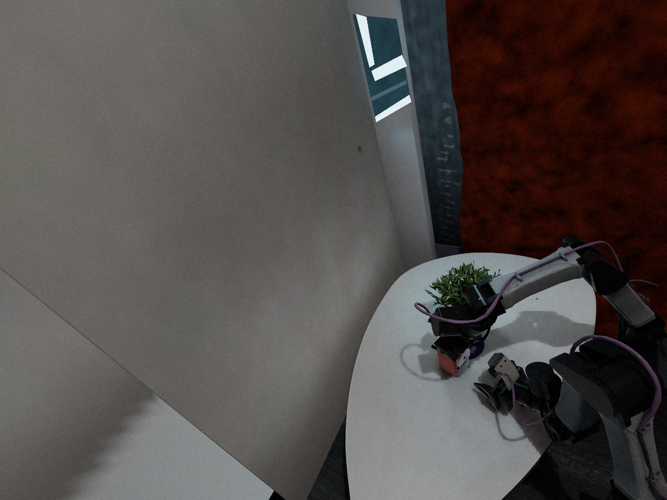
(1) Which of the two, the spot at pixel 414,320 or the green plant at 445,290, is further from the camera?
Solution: The spot at pixel 414,320
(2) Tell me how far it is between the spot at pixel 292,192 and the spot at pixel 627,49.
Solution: 891 mm
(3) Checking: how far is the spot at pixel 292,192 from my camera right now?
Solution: 914 mm
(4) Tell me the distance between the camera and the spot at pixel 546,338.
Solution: 1023 mm
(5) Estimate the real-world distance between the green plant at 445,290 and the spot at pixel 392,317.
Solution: 303 mm
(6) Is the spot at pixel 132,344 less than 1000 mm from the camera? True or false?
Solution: True
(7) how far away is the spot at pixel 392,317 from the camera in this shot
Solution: 1254 mm
